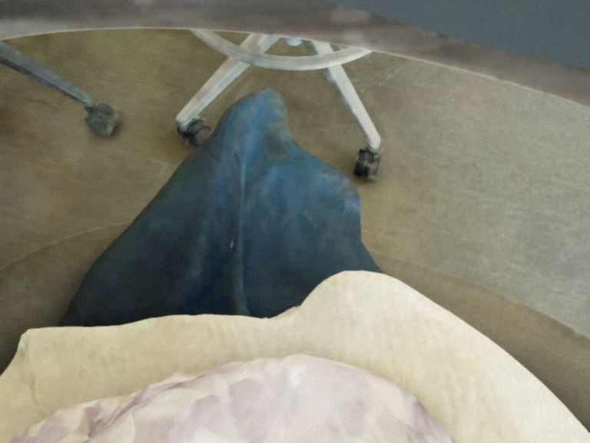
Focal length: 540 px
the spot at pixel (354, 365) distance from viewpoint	9.2 inches
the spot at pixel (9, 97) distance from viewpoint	49.7 inches
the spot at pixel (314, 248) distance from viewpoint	13.1 inches
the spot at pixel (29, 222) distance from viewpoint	44.5 inches
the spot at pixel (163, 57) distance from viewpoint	51.8 inches
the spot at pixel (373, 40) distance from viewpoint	7.7 inches
